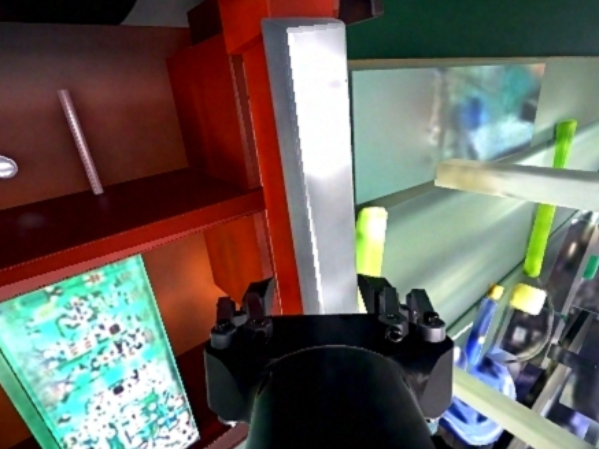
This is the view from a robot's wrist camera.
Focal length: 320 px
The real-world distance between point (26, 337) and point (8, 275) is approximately 3 cm.
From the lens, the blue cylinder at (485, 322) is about 96 cm away.
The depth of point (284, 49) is 13 cm.
